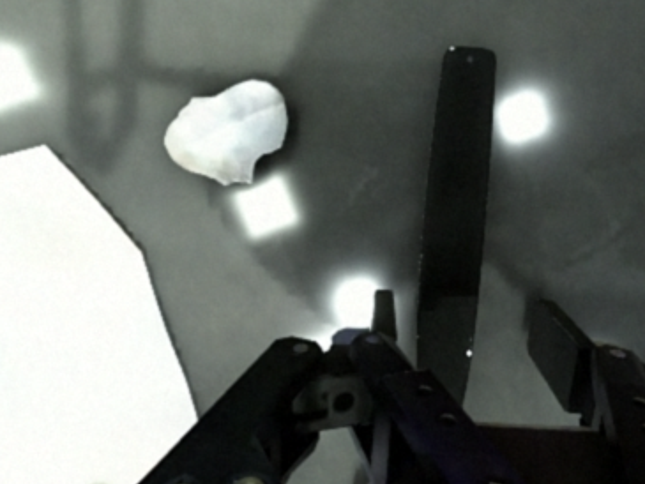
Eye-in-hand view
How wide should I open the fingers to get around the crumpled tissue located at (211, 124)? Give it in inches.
Maybe 1.2 in.
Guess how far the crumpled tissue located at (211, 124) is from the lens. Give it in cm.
Its depth is about 14.4 cm.
